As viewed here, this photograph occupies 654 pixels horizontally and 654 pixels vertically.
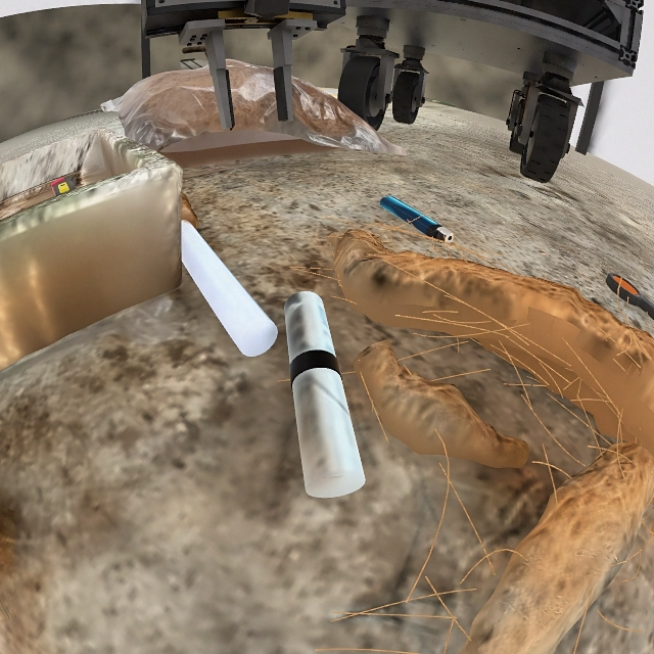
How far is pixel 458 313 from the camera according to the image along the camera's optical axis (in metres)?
0.128

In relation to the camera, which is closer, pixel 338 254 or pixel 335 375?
pixel 335 375

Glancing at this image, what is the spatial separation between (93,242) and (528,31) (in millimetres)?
528

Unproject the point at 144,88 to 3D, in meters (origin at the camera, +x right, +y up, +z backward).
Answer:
(-0.227, 0.297, -0.306)

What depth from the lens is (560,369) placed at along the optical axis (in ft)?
0.386

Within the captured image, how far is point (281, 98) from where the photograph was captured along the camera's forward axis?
21.8 centimetres

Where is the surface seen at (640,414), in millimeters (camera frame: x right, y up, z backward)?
(114, -32, -83)

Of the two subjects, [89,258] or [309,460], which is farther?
[89,258]

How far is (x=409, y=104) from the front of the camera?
2.297 ft

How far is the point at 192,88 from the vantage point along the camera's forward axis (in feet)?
0.989

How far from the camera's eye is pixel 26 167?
264 mm

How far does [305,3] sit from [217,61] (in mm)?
83

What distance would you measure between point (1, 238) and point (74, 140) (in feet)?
1.060

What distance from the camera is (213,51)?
173 mm

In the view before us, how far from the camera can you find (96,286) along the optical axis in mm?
143

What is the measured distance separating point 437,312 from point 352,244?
0.060m

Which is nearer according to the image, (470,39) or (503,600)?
(503,600)
